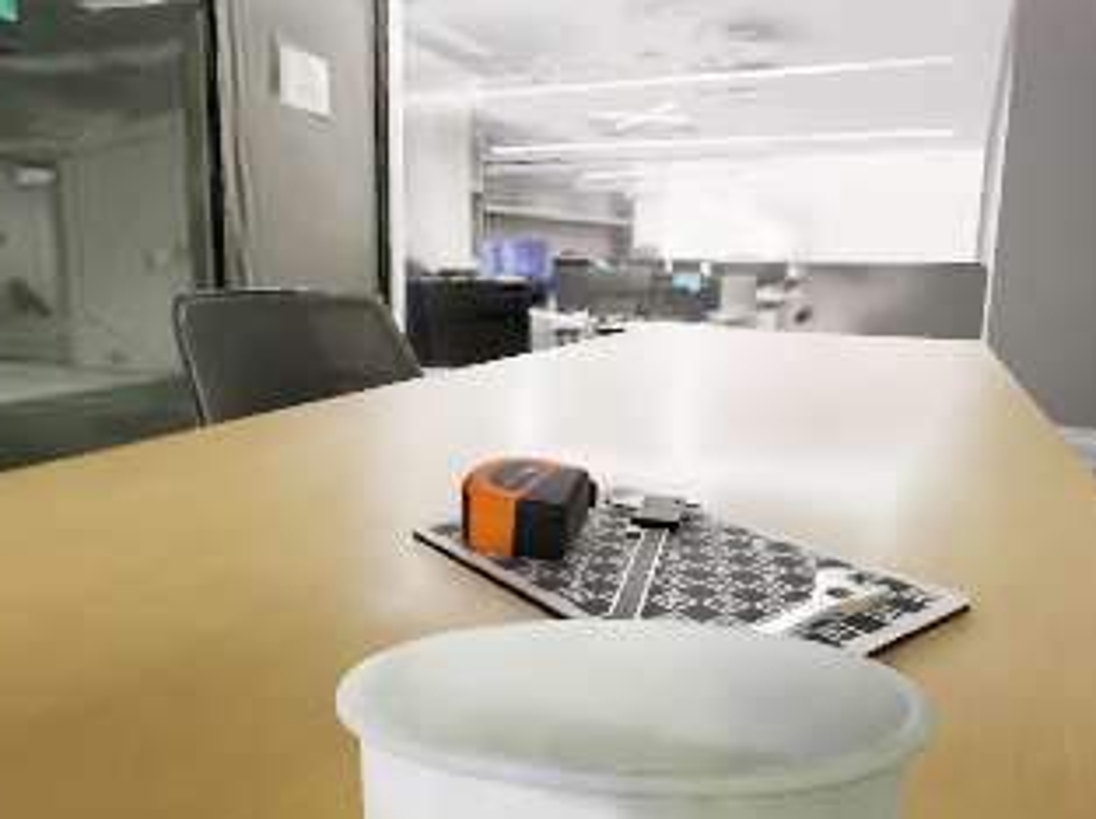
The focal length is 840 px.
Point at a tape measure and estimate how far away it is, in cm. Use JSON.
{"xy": [540, 498], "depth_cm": 52.7}
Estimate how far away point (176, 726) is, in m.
0.349
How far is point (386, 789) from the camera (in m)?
0.109
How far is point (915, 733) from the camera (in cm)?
10.4
